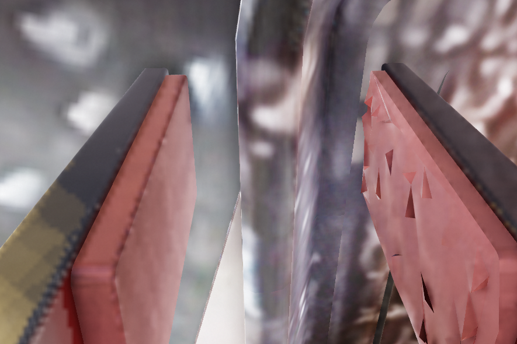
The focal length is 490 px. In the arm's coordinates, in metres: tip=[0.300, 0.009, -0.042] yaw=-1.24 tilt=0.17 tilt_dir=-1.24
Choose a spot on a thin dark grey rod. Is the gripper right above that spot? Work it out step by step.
Thin dark grey rod: pixel (375, 343)
Going straight down, the gripper lands at: (250, 83)
Gap right in the image ≈ 0.034 m
Gap up in the image ≈ -0.085 m
Image right, in the arm's axes = (cos(yaw), sin(yaw)) = (cos(-1.24), sin(-1.24)) = (0.325, -0.946)
Image up, in the arm's axes = (-sin(yaw), cos(yaw)) = (0.946, 0.325)
Move = gap right · image right + gap up · image up = 0.034 · (0.325, -0.946) + (-0.085) · (0.946, 0.325) = (-0.069, -0.060) m
Goal = tip + move = (0.300, 0.009) + (-0.069, -0.060) = (0.231, -0.051) m
Distance to move = √((-0.069)² + (-0.060)²) = 0.091 m
Lined up (within 0.02 m)? 0.091 ≥ 0.02, so no
